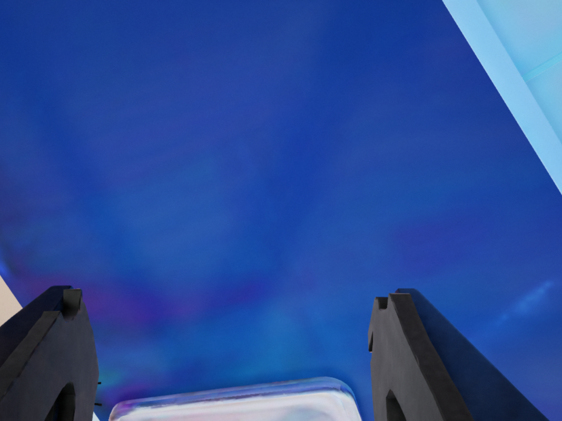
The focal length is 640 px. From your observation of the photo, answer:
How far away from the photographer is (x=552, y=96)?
0.396ft

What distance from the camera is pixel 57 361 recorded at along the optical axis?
0.07 meters

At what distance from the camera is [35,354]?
6.5cm

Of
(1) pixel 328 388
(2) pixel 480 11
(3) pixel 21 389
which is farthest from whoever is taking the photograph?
(1) pixel 328 388

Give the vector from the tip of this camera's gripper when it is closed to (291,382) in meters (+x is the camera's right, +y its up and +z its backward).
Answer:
(0.011, -0.065, -0.209)

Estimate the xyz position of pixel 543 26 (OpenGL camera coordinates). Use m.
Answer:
(0.046, 0.032, -0.114)

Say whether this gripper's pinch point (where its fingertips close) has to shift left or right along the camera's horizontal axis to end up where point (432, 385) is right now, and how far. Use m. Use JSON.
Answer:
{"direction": "right", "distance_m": 0.021}

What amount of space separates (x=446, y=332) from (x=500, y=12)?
0.217 ft

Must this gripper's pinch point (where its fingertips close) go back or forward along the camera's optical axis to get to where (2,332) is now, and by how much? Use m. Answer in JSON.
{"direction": "back", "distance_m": 0.018}

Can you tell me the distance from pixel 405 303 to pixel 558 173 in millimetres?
64

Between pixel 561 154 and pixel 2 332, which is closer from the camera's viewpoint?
pixel 2 332

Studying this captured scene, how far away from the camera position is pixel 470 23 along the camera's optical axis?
4.36 inches

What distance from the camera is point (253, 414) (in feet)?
1.02

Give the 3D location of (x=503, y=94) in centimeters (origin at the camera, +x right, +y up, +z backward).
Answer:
(4.0, 2.1, -11.7)

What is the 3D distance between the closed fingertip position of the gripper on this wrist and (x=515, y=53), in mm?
71

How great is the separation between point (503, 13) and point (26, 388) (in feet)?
0.32

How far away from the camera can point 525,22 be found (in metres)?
0.11

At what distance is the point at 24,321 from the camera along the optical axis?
0.241ft

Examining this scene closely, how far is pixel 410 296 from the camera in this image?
7.7 centimetres

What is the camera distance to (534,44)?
116mm

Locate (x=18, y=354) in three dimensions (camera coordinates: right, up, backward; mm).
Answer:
(-26, -15, -64)

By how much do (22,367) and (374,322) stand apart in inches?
1.82

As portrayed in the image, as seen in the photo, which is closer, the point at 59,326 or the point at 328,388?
the point at 59,326

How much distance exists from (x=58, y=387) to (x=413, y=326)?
4.1 cm

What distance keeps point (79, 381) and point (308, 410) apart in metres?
0.24

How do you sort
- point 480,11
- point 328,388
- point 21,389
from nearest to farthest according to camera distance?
1. point 21,389
2. point 480,11
3. point 328,388

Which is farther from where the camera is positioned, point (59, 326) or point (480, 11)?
point (480, 11)
